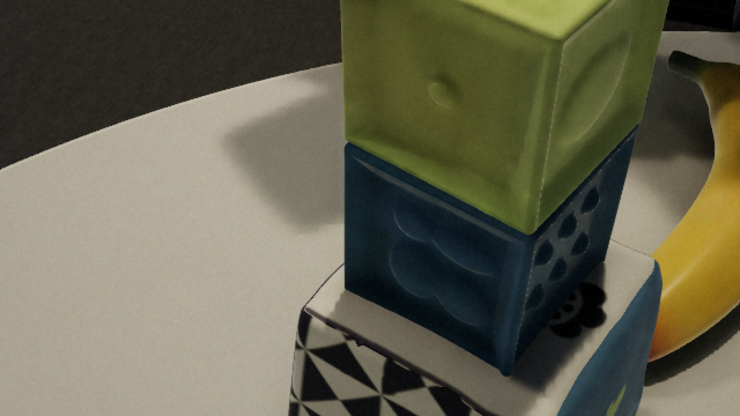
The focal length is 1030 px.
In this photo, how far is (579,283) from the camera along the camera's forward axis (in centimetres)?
28.6

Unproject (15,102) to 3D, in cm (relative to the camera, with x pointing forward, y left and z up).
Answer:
(168.9, 58.3, 17.4)

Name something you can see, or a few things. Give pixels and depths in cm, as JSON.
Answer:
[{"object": "blue block", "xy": [519, 280], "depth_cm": 23.7}]

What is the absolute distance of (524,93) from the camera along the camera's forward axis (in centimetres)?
20.8

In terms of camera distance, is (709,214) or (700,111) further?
(700,111)

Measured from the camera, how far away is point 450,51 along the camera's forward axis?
215mm

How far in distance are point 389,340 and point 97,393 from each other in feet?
0.438

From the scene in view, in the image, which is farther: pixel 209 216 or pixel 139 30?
pixel 139 30

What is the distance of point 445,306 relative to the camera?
0.265 meters

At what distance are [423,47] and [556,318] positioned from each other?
9.4 cm

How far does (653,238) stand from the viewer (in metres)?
0.412

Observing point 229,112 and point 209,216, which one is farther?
point 229,112

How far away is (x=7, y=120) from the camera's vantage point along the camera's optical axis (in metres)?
1.653

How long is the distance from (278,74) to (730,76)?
135.4cm

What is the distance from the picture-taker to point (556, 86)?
0.200 m

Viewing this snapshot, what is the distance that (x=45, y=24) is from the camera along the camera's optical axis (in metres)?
1.856

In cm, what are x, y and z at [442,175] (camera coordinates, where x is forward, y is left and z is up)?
(23.7, -1.7, 0.8)

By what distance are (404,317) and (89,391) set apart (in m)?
0.137
